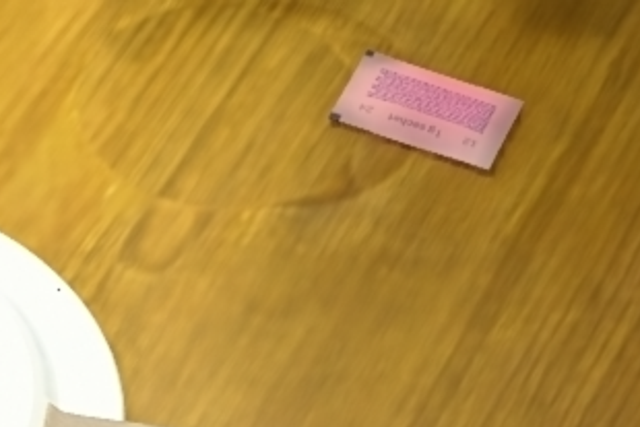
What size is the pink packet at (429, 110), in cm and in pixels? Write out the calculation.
Real size: about 5.4 cm
Edges: (349, 84), (505, 136)
Apparent size = sqrt((505 - 349)^2 + (136 - 84)^2) = 164 px
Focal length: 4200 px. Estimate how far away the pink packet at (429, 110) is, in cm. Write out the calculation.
Distance from the camera = focal length * real size / apparent size = 4200 * 5.4 / 164 = 138.3 cm
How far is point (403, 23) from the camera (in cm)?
138.9
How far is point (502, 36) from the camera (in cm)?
138.6
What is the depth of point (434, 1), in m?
1.397
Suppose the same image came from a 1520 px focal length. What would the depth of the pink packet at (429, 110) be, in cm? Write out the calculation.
Distance from the camera = focal length * real size / apparent size = 1520 * 5.4 / 164 = 50.0 cm
